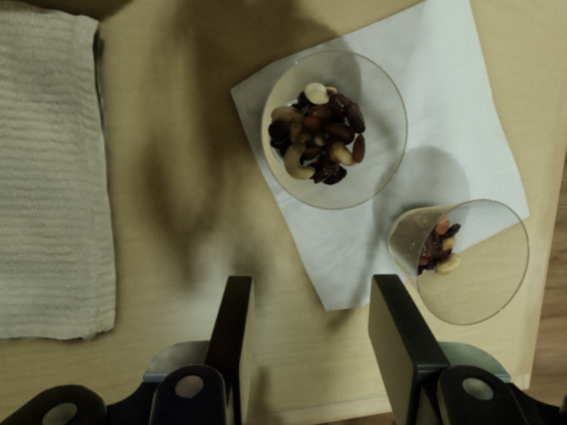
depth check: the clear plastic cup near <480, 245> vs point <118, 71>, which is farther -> the clear plastic cup near <480, 245>
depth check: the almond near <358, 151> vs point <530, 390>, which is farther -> point <530, 390>
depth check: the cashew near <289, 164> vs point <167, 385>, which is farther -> the cashew near <289, 164>
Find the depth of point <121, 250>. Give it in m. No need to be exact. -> 0.25 m
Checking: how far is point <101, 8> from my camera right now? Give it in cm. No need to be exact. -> 22 cm
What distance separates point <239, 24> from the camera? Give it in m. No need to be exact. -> 0.24 m
